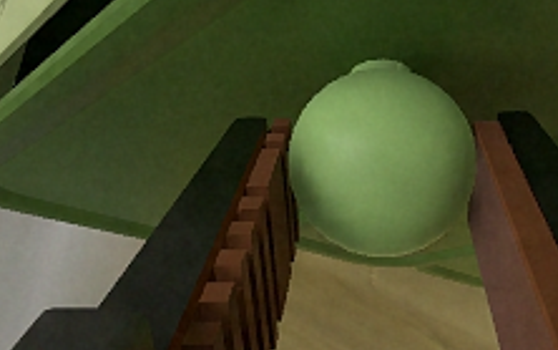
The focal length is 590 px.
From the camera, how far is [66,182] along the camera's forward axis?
0.120m

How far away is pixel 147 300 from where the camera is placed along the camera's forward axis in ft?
0.146

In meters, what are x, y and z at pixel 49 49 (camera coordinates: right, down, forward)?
(-0.054, -0.030, 0.145)

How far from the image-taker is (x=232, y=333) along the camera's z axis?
44 millimetres

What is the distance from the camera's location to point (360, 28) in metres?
0.064

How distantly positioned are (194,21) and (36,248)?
1.206 ft

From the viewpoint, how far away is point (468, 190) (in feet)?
0.208

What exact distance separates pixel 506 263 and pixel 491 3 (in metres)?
0.026

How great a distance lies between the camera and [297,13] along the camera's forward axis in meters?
0.063

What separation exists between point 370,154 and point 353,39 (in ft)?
0.050

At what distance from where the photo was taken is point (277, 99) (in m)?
0.082

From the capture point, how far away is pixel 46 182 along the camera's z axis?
121mm

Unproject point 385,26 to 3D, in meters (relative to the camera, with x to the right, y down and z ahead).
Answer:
(0.012, -0.016, 0.063)

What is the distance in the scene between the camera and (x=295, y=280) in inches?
14.41

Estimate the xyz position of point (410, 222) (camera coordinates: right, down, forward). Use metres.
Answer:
(0.014, 0.005, 0.061)
